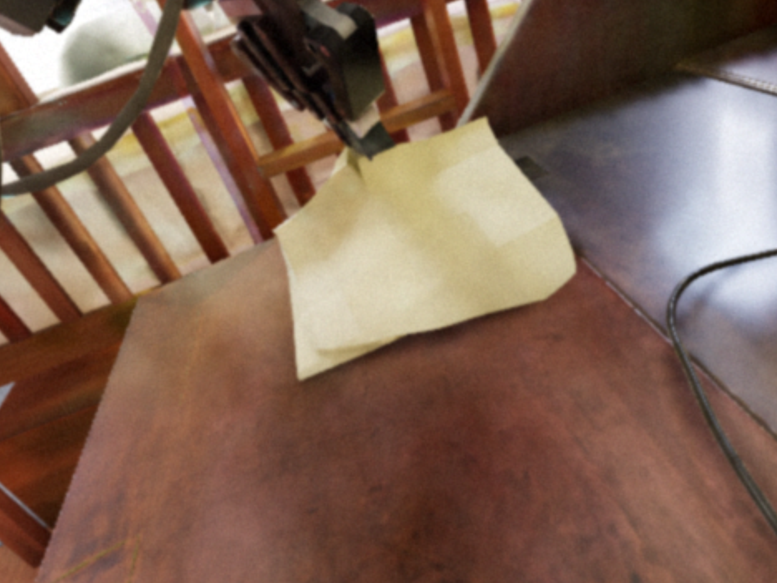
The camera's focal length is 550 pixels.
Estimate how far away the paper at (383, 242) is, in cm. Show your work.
Real size ≈ 16.6 cm
Endpoints: (287, 275), (537, 192)
Apparent size = √((537 - 287)² + (275 - 192)²) = 263 px
Depth = focal length × real size / apparent size = 550 × 16.6 / 263 = 34.7 cm
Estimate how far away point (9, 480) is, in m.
1.209
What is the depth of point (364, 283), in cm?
33.0
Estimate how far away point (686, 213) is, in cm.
33.9
